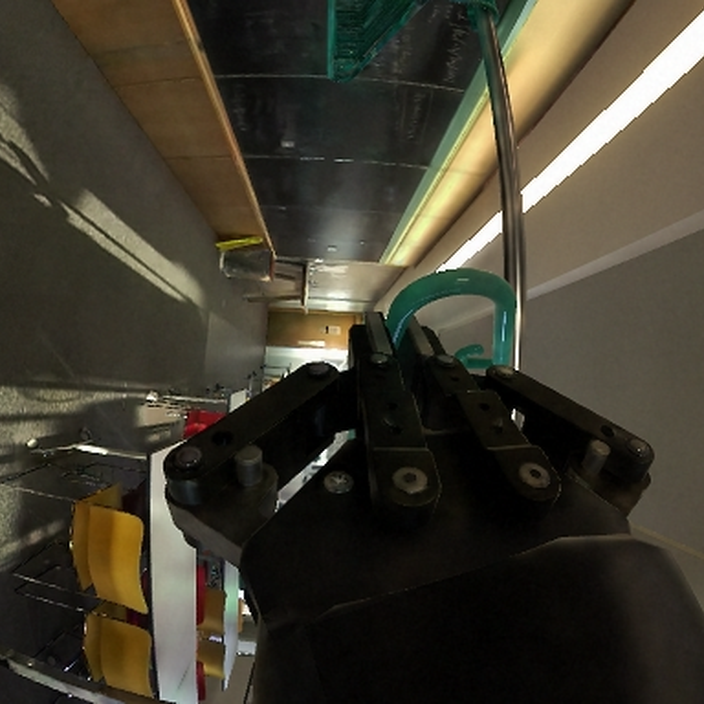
Query: I want to know the distance between the gripper fingertips and the metal clothes rack at (499,105).
Result: That's about 40.7 centimeters.
